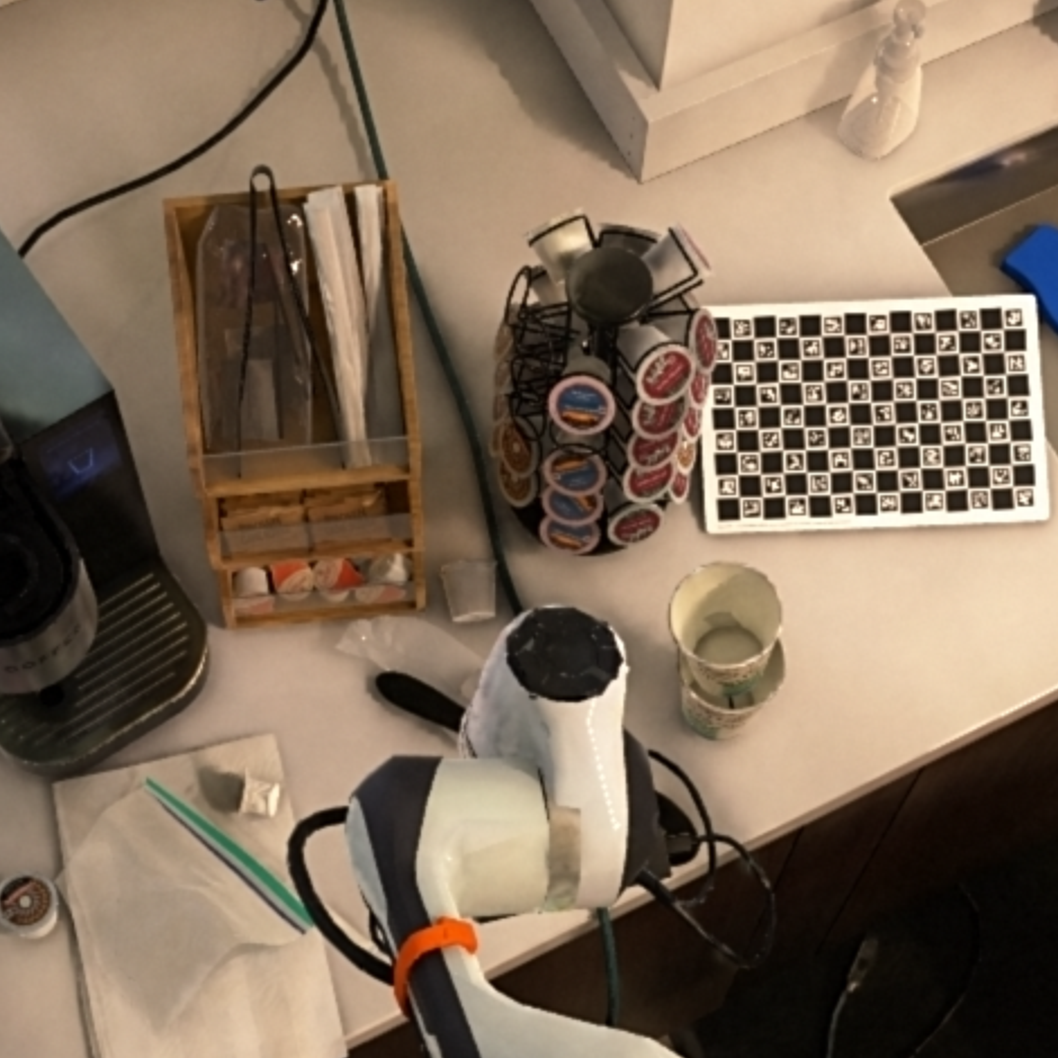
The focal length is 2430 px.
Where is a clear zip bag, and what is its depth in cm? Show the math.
Position in the image: (183, 935)
Endpoints: (96, 957), (237, 846)
Apparent size = sqrt((237 - 96)^2 + (957 - 846)^2) = 179 px
Real size: about 14.1 cm
Distance from the camera = focal length * real size / apparent size = 2430 * 14.1 / 179 = 191.4 cm
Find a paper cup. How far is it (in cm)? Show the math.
Position in the image: (716, 590)
Endpoints: (668, 603), (772, 647)
Apparent size = sqrt((772 - 668)^2 + (647 - 603)^2) = 113 px
Real size: about 8.7 cm
Distance from the camera = focal length * real size / apparent size = 2430 * 8.7 / 113 = 187.1 cm
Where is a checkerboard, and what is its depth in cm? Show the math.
Position in the image: (915, 383)
Endpoints: (868, 301), (876, 526)
Apparent size = sqrt((876 - 868)^2 + (526 - 301)^2) = 225 px
Real size: about 19.7 cm
Distance from the camera = focal length * real size / apparent size = 2430 * 19.7 / 225 = 212.8 cm
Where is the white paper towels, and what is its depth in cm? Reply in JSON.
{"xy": [259, 1023], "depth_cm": 191.9}
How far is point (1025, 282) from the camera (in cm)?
239.3
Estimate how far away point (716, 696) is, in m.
2.029
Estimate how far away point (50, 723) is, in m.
1.968
